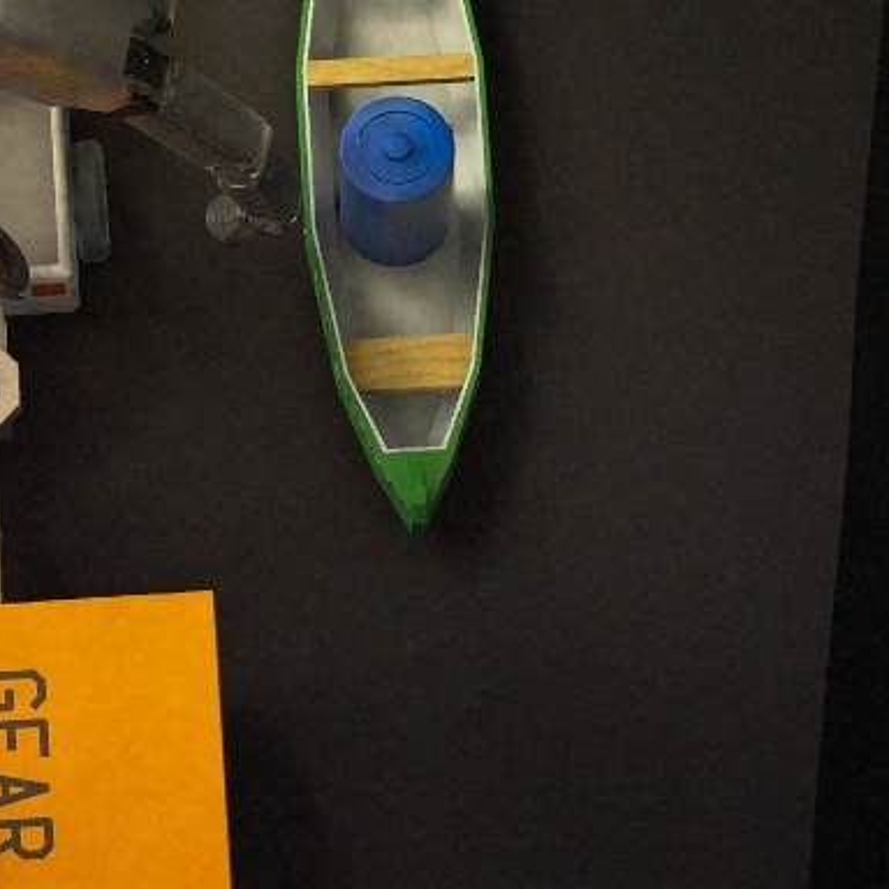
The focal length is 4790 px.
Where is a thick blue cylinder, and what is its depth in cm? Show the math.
Location: (410, 170)
Endpoints: (340, 181), (453, 181)
Size in the image = 453 - 340 = 113 px
Actual size ≈ 3.2 cm
Distance from the camera = focal length * actual size / size in the image = 4790 * 3.2 / 113 = 135.6 cm
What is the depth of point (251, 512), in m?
1.416
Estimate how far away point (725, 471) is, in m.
1.418
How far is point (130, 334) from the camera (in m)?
1.432
